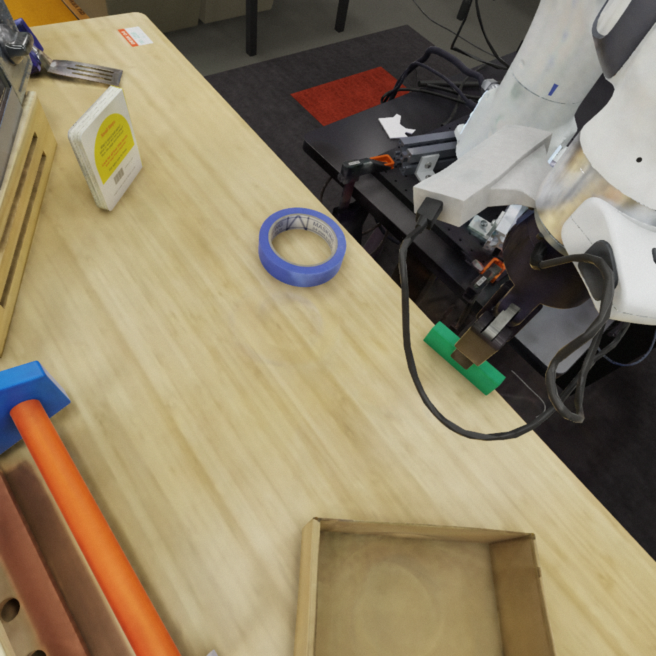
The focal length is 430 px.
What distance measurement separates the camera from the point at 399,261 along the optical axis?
0.251 meters

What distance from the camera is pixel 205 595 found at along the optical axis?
332 mm

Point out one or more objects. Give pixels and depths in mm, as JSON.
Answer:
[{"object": "blue masking tape", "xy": [330, 230], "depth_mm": 517}, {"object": "book", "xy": [114, 148], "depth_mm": 477}, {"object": "spatula", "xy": [35, 57], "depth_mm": 586}]

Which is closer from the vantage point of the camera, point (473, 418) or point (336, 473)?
point (336, 473)

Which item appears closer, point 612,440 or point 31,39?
point 31,39

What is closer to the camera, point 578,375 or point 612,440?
point 578,375

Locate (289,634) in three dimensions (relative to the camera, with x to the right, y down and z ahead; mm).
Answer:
(-29, 234, 329)

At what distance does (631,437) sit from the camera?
142.4cm

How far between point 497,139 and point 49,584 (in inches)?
18.50

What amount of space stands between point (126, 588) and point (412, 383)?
30.5 centimetres

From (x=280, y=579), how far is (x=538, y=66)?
64.6 centimetres

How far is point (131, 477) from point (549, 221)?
376 mm

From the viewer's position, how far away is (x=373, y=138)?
31.80 inches

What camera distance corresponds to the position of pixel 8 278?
41.8cm

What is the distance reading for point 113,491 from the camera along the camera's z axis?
0.357 meters

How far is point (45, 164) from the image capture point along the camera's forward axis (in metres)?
0.503

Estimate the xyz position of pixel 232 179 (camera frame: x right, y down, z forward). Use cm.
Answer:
(-12.6, -19.6, 56.5)

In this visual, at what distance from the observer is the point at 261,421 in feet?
1.341
